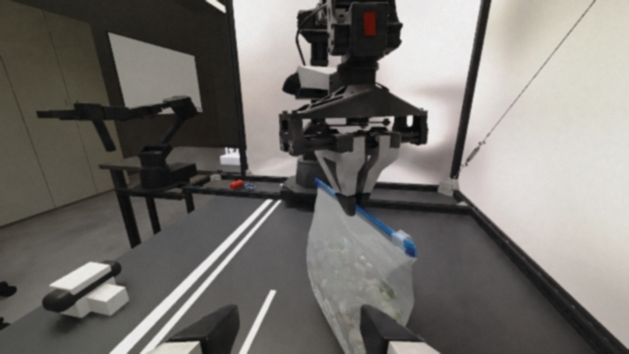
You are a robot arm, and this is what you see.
camera proximity the point at (115, 176) vs the point at (150, 304) = the point at (150, 304)
camera-to-point at (279, 299) distance = 35.7 cm
the point at (134, 236) distance from the point at (115, 176) = 68.8 cm
the point at (134, 236) range from camera = 87.9 cm
viewer distance to the point at (136, 346) = 28.9 cm
